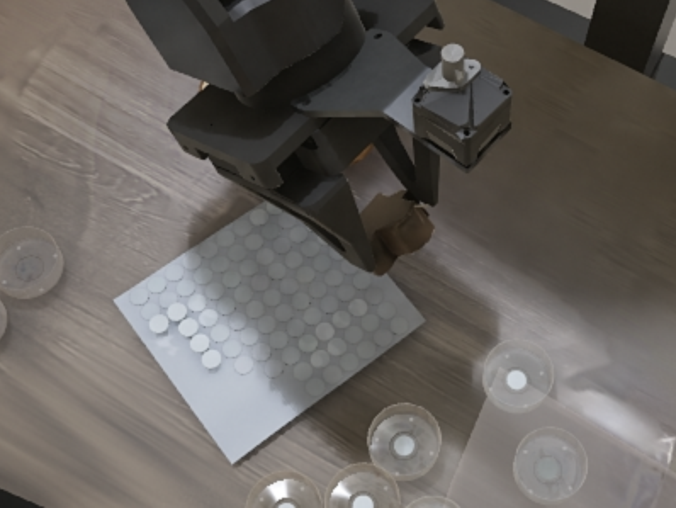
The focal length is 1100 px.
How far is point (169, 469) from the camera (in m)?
0.56
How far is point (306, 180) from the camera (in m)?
0.43
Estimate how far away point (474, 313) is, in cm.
60.5
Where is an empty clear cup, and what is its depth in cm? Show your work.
Location: (19, 264)
Opposite edges: (8, 231), (40, 295)
Apparent span = sqrt((40 - 8)^2 + (295 - 231)^2) = 72 px
Physical span: about 4.0 cm
Depth = focal length * physical span / apparent span = 1100 * 4.0 / 72 = 61.1 cm
